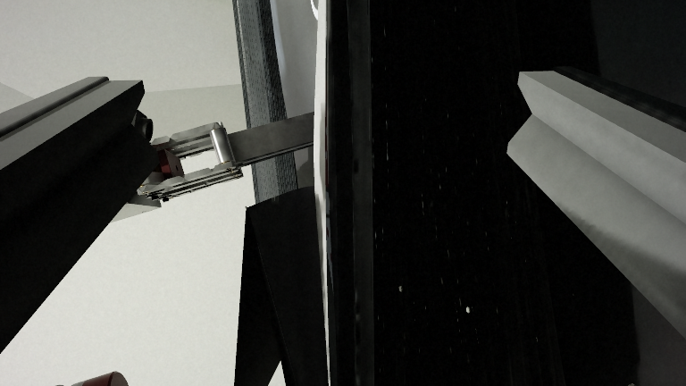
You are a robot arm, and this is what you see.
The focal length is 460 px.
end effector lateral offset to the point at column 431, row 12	6.8 centimeters right.
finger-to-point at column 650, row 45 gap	14.8 centimeters.
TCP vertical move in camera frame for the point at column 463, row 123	Down.
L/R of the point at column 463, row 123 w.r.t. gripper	Right.
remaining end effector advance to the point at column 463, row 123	16.1 centimeters.
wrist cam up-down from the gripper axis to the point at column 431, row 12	0.3 centimeters up.
